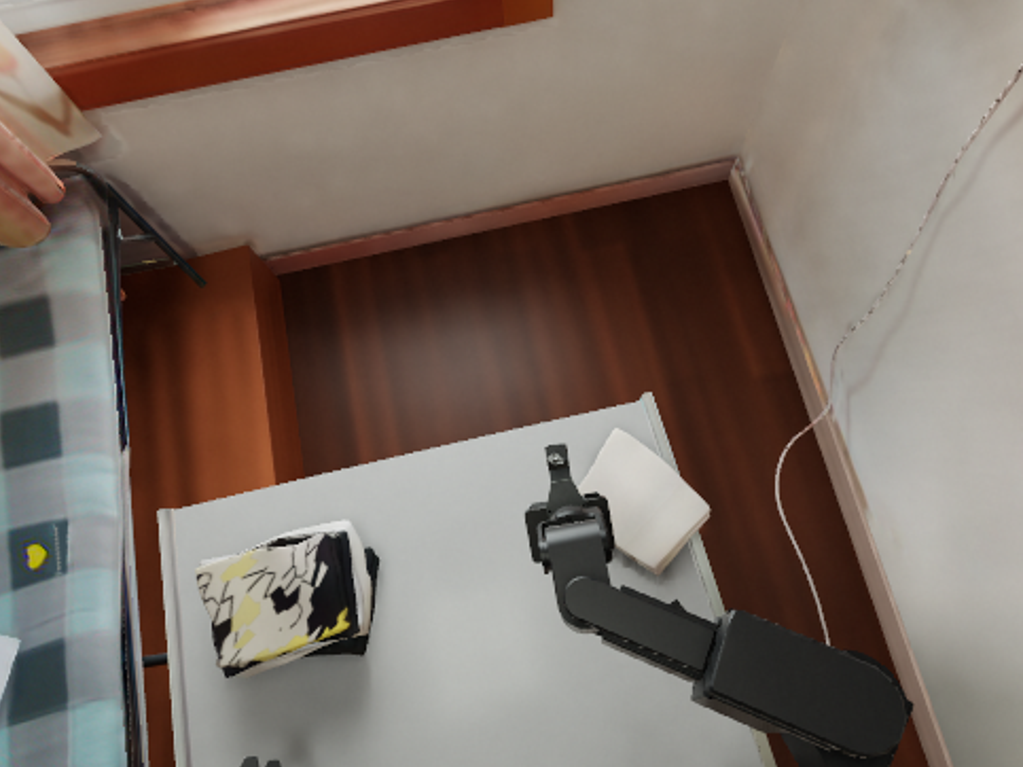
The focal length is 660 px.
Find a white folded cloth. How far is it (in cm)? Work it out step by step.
Position in the image: (638, 526)
Edges: (594, 464), (685, 544)
Size in the image = sqrt((685 - 594)**2 + (544 - 464)**2) = 121 px
Actual size ~ 18.7 cm
Depth = focal length * actual size / size in the image = 660 * 18.7 / 121 = 102.0 cm
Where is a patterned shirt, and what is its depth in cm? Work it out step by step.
Position in the image: (308, 581)
Edges: (211, 619), (342, 582)
Size in the image = sqrt((342 - 211)**2 + (619 - 582)**2) = 136 px
Actual size ~ 18.8 cm
Depth = focal length * actual size / size in the image = 660 * 18.8 / 136 = 91.2 cm
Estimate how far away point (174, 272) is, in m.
1.767
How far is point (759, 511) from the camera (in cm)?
176.3
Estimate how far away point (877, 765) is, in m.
0.577
